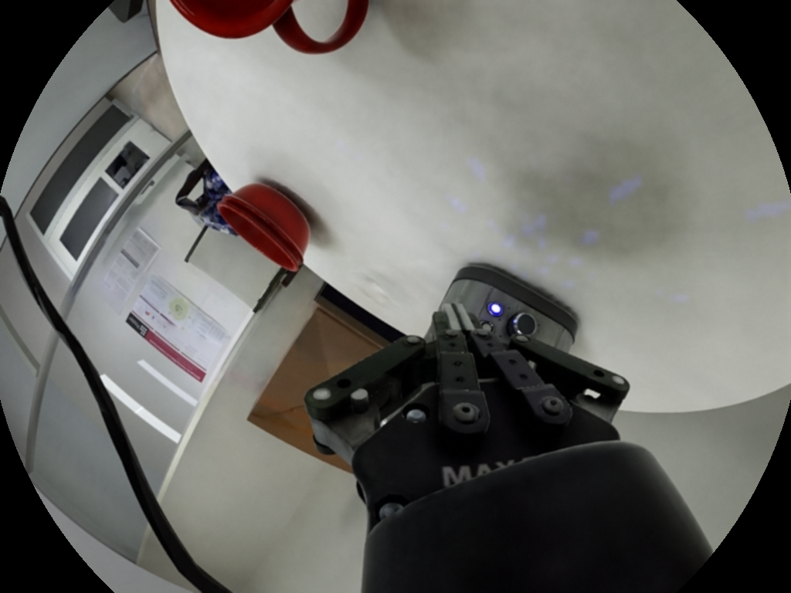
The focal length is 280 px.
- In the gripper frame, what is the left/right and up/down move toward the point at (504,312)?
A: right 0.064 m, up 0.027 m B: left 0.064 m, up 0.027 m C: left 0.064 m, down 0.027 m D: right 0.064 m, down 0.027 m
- D
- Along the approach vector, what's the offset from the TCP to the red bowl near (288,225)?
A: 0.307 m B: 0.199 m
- B
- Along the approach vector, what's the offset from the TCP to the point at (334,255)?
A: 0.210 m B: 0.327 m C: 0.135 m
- B
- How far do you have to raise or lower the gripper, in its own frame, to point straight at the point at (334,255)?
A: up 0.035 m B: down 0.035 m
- B
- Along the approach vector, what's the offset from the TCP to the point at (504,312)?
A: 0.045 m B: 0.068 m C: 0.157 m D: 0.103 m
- B
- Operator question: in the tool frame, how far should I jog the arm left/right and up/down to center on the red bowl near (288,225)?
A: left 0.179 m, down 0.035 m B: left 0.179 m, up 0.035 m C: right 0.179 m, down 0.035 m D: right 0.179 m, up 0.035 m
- B
